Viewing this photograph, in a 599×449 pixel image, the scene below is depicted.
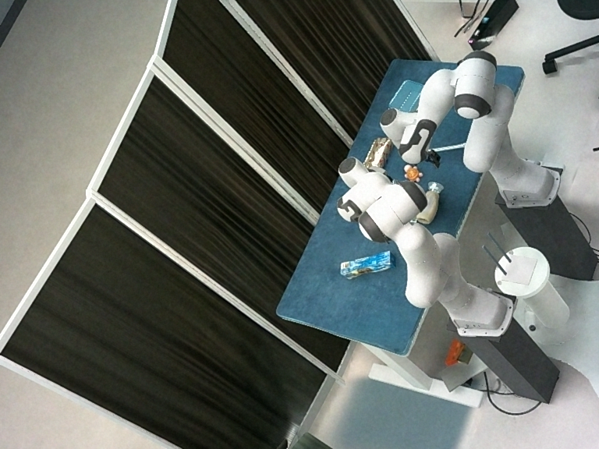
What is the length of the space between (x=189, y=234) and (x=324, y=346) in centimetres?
102.7

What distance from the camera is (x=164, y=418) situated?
148.37 inches

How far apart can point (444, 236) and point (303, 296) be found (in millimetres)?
832

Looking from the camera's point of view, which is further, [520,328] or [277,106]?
[277,106]

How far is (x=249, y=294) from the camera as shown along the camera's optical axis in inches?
156.09

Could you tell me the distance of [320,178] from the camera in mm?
4305

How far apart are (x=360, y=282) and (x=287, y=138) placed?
0.68m

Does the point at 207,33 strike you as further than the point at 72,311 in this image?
Yes

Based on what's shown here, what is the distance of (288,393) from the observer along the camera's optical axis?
13.982ft

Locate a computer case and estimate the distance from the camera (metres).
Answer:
[501, 11], 4.982 metres

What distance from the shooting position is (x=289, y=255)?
4.13 m

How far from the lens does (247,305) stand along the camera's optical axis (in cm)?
395.3

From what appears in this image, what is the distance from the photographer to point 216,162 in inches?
146.39

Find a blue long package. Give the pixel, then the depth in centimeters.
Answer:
(385,258), 377.4 centimeters

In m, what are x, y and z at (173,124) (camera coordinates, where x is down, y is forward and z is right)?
(-0.343, 3.522, -0.431)

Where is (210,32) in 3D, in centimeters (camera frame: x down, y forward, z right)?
(-69.1, 370.4, -32.1)

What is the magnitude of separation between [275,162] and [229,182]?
0.28 meters

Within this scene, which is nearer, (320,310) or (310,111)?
(320,310)

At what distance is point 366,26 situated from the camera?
4.17 metres
